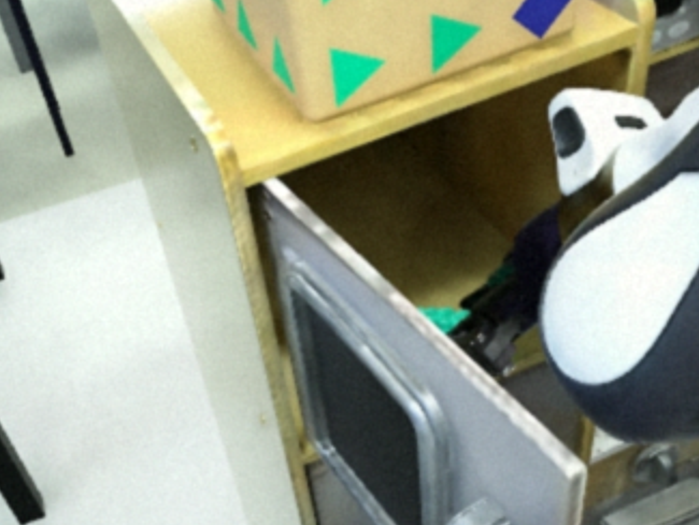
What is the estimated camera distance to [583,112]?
20.04 inches

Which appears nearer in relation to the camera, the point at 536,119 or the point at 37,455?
the point at 536,119

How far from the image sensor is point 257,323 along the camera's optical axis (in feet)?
1.78

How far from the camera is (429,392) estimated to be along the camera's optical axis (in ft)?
1.33

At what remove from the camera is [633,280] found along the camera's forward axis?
0.34 metres

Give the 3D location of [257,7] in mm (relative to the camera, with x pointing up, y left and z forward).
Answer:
(145, 53, 501)

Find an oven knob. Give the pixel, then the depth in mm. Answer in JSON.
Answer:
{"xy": [665, 459], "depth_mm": 868}

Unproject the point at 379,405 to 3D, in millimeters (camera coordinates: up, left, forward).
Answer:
(-77, -16, 474)

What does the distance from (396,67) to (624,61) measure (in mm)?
163

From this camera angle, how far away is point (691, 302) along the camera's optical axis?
321mm

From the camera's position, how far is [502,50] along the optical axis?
52.1 centimetres

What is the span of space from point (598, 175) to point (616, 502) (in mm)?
555

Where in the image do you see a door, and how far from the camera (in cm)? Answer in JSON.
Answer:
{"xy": [401, 463], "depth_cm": 48.5}

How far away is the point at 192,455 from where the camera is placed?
1.58 m

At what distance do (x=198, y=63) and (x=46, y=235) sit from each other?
168.0 centimetres

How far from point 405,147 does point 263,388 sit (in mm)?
395

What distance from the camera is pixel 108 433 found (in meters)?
1.63

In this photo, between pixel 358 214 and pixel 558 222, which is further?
pixel 358 214

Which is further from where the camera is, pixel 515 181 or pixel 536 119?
pixel 515 181
